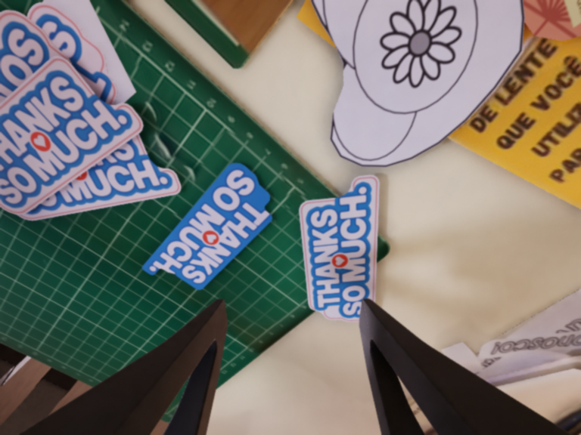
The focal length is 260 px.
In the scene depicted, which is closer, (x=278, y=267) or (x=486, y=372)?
(x=278, y=267)

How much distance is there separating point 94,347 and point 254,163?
0.17 metres

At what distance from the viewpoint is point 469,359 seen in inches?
6.70

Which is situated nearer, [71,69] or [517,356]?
[71,69]

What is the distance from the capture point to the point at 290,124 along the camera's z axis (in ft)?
0.38

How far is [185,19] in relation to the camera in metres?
0.10

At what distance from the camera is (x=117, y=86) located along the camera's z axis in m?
0.11

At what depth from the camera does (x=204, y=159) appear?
0.12 metres

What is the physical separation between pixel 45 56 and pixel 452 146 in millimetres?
171

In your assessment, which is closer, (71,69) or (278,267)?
(71,69)

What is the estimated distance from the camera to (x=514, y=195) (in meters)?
0.12

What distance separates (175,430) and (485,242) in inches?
6.10

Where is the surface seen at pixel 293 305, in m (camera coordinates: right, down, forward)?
(0.002, 0.052, 0.154)

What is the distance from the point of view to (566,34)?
95 mm

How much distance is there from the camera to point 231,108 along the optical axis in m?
0.11

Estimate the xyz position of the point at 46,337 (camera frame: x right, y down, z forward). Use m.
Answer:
(-0.159, 0.078, 0.171)

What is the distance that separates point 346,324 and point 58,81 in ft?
0.60
